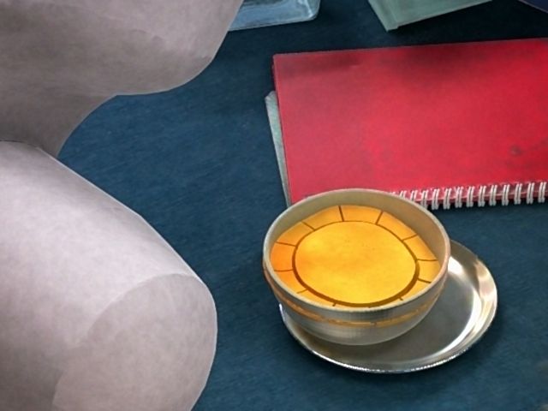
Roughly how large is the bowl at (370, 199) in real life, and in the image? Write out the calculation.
Real span ≈ 11.5 cm
Edge pixels: (265, 266), (448, 266)
Span in the image = 448 − 265 = 183 px
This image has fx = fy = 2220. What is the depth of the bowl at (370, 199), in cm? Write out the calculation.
Depth = focal length × real span / span in the image = 2220 × 11.5 / 183 = 139.5 cm
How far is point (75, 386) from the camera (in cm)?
88.4
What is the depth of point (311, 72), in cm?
161.6
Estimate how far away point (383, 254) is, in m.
1.415
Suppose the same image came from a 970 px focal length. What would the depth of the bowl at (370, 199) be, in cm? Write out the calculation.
Depth = focal length × real span / span in the image = 970 × 11.5 / 183 = 61.0 cm
